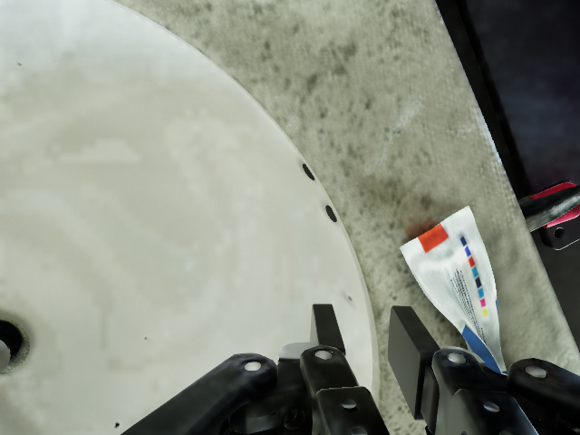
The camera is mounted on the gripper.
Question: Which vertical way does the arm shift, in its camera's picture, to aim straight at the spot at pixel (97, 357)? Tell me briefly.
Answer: Should be down.

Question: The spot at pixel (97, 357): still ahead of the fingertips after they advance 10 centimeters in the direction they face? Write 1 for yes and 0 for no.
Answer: 1

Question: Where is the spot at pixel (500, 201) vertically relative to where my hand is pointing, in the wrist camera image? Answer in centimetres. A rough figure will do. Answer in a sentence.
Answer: I'd say 3 centimeters up.

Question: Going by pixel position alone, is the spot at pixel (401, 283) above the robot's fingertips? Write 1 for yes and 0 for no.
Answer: 1.

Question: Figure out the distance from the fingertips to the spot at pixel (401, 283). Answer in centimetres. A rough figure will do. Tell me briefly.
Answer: About 12 centimeters.

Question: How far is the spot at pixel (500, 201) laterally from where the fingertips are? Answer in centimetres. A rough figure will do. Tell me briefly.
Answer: 10 centimeters to the right, approximately.

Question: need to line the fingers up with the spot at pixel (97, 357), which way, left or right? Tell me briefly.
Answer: Going by the photo, left.

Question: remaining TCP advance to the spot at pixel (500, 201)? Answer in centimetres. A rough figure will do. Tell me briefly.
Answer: Estimated 11 centimeters.

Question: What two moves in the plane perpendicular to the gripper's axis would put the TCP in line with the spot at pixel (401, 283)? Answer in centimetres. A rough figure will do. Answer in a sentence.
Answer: Move the gripper 4 centimeters to the right and 2 centimeters down.

